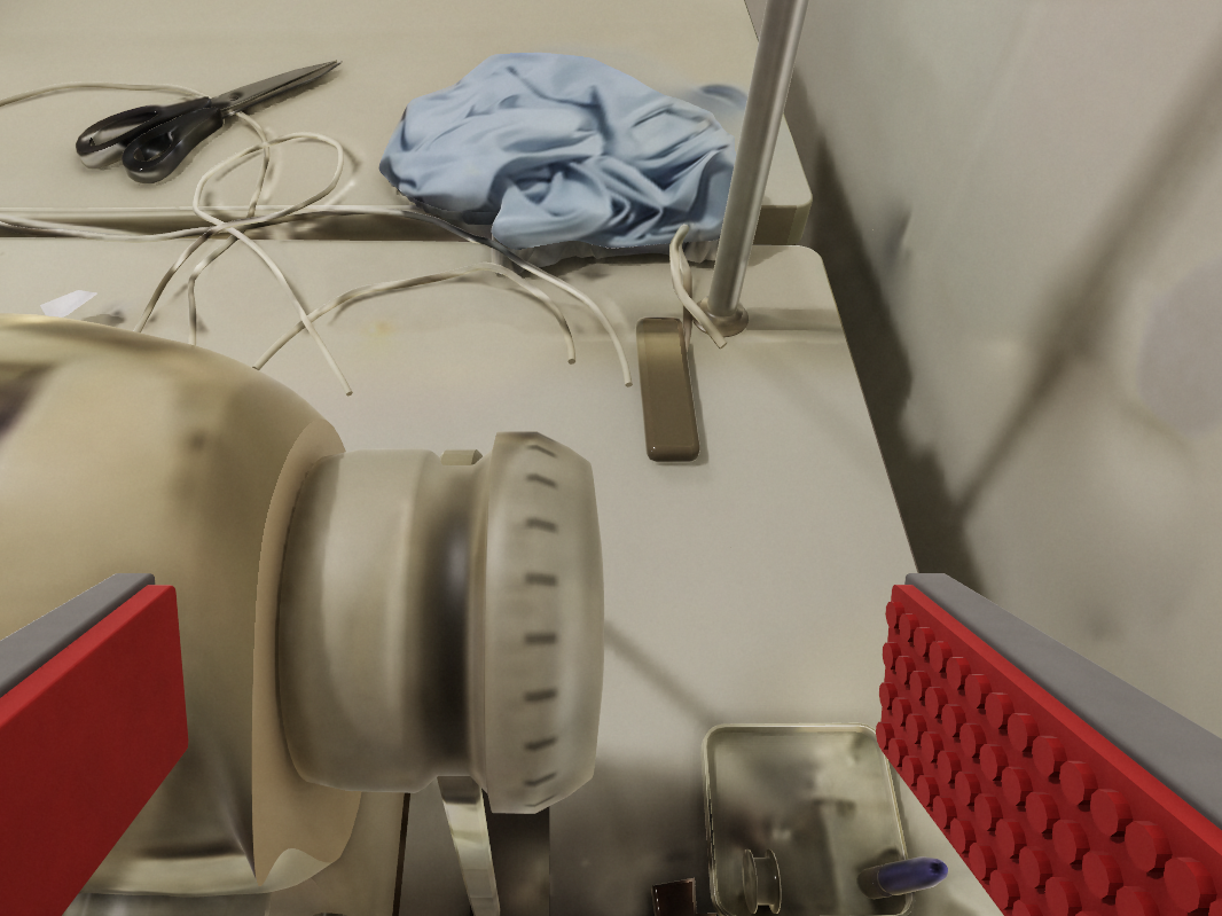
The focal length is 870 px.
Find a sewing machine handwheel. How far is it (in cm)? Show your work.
Location: (506, 605)
Opposite edges: (279, 622), (603, 622)
Size in pixels = 603 - 279 = 324 px
Physical size ≈ 6.1 cm
Distance = focal length * physical size / size in pixels = 870 * 6.1 / 324 = 16.4 cm
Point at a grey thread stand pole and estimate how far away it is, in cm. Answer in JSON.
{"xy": [768, 86], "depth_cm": 38.4}
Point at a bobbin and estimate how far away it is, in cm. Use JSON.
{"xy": [756, 878], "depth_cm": 29.8}
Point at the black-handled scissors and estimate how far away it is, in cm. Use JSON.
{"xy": [158, 123], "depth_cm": 61.7}
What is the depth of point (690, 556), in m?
0.402
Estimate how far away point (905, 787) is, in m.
0.337
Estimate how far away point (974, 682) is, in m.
0.082
